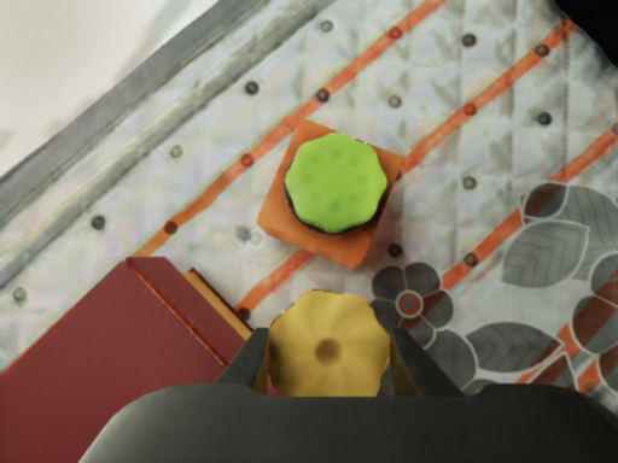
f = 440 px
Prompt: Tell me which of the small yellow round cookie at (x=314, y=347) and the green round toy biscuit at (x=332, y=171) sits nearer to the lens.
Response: The small yellow round cookie is closer.

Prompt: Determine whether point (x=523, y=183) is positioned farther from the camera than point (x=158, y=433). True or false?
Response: true

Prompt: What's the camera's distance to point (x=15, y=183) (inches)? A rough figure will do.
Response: Looks like 11 inches.

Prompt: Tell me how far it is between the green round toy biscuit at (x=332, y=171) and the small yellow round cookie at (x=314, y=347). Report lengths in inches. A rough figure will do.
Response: Somewhere around 3 inches.

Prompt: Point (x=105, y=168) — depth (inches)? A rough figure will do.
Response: Its depth is about 11 inches.

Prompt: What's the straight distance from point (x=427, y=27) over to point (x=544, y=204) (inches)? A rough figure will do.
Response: Estimated: 5 inches.

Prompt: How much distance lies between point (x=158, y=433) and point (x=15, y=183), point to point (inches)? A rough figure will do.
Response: Estimated: 12 inches.

